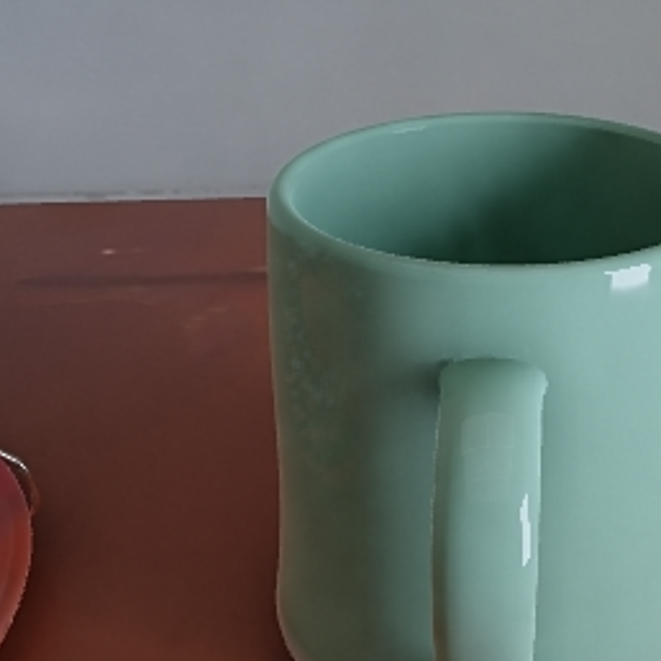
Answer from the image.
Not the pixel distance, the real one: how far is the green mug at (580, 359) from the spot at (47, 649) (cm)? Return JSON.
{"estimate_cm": 13.9}
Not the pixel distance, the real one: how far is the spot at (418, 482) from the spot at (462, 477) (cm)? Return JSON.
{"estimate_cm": 3.0}
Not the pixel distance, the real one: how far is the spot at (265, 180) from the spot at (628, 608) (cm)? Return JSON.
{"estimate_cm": 32.4}
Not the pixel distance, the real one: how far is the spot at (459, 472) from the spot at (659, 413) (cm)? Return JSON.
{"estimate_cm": 4.4}
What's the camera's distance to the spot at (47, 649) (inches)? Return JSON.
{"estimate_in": 8.8}
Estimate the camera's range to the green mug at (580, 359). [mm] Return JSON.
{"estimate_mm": 152}
